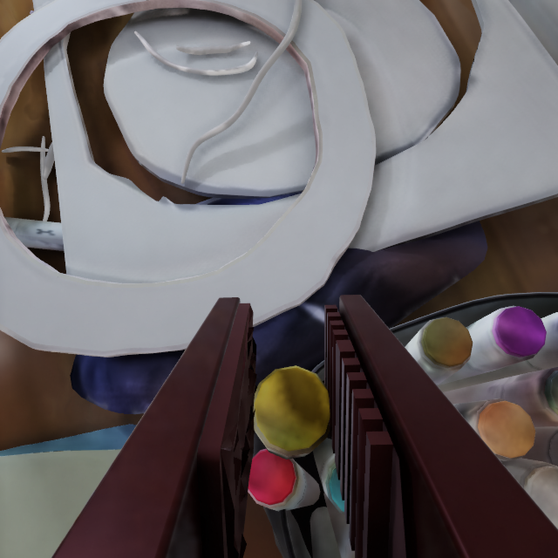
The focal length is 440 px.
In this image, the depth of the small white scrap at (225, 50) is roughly 28 cm.
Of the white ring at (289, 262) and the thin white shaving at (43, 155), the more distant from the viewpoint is the thin white shaving.
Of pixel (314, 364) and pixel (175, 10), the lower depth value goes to pixel (314, 364).
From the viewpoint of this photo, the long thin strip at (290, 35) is 26 cm away.
